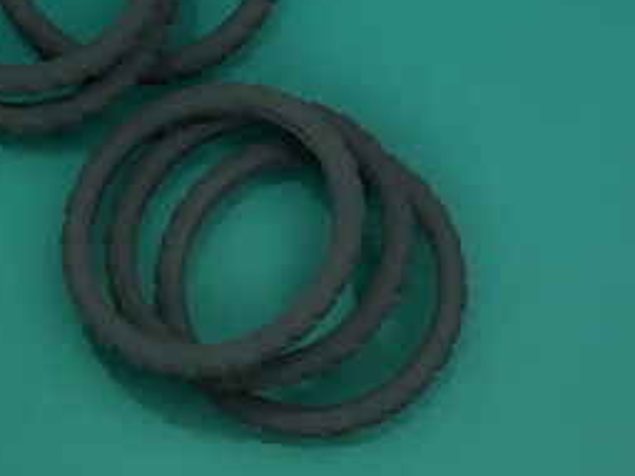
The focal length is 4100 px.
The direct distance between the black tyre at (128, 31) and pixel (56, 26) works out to 0.016 metres.
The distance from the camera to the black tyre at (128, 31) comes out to 0.493 metres.
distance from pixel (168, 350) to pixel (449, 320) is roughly 0.035 metres
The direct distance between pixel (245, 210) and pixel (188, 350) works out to 0.024 metres.
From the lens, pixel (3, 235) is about 0.499 metres away.
